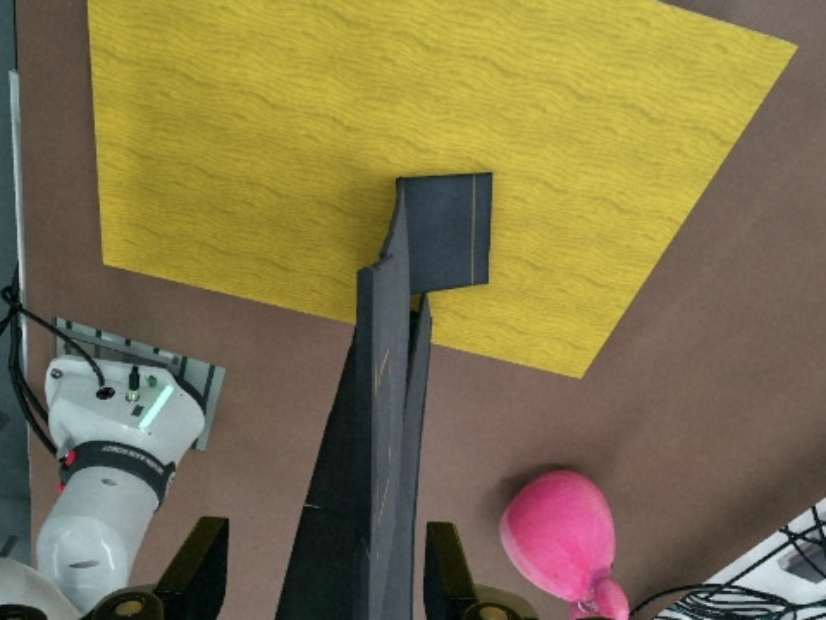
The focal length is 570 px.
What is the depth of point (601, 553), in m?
0.795
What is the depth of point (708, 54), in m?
0.432
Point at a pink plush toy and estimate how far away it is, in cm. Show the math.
Pixel: (568, 546)
Edge pixels: (511, 559), (614, 540)
Apparent size = sqrt((614 - 511)**2 + (559 - 540)**2) = 105 px
Real size ~ 15.0 cm
Distance from the camera = focal length * real size / apparent size = 570 * 15.0 / 105 = 81.4 cm
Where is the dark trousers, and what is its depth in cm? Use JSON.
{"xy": [358, 529], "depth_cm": 14.4}
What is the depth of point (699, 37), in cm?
42.6
